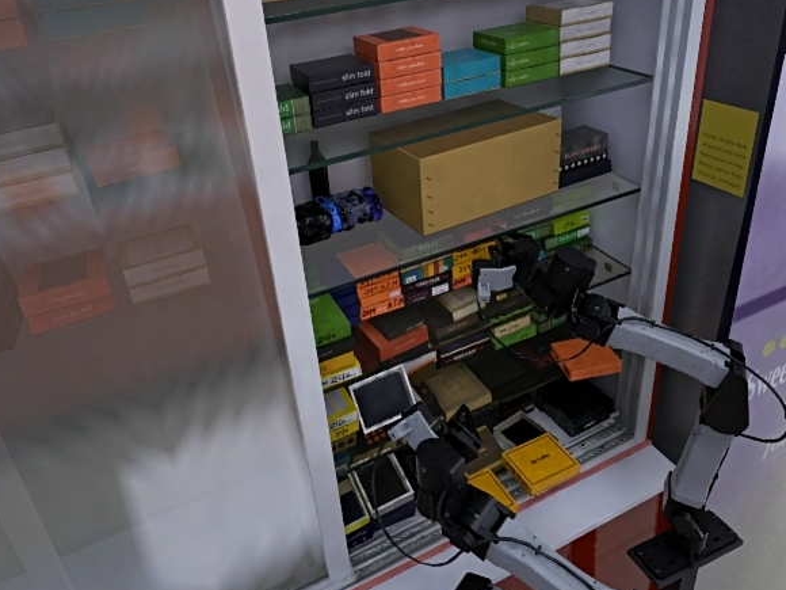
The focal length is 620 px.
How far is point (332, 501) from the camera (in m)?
1.093
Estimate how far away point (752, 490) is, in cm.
144.9
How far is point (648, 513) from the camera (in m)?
1.382
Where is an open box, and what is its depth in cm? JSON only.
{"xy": [354, 529], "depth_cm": 125.4}
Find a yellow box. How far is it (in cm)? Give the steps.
Location: (530, 460)
Edge pixels: (529, 441), (552, 486)
Size in the image = √((552 - 529)² + (486 - 441)²) = 51 px
Actual size ≈ 11.0 cm
Distance = focal length · actual size / size in the image = 620 · 11.0 / 51 = 133.7 cm
